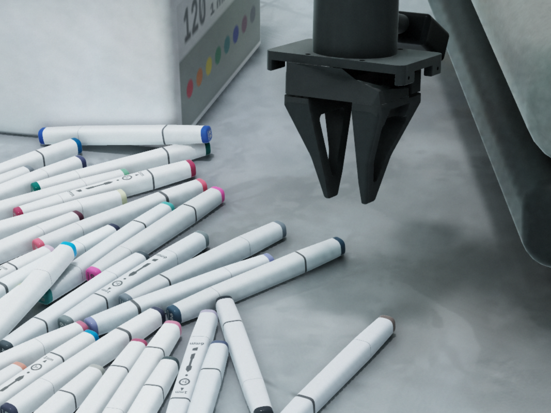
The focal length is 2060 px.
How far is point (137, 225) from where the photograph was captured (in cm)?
156.0

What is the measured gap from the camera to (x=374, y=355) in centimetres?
140.4

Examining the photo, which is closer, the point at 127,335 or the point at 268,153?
the point at 127,335

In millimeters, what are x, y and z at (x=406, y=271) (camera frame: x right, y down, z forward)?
(95, 48, 1503)

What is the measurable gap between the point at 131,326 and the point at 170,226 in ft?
0.49

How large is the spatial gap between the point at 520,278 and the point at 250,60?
0.46 meters

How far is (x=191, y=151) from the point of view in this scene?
5.502ft

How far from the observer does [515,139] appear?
4.721ft

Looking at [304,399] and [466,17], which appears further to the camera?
[466,17]

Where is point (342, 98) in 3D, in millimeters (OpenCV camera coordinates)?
(44, -70, 1344)

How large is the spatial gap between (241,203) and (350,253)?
122 mm

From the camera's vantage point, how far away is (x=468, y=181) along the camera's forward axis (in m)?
1.62

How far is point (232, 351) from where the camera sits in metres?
1.40

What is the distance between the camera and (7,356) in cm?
140.4

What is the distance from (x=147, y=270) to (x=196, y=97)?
0.887ft

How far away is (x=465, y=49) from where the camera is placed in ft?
5.25

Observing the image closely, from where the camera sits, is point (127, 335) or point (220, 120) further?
point (220, 120)
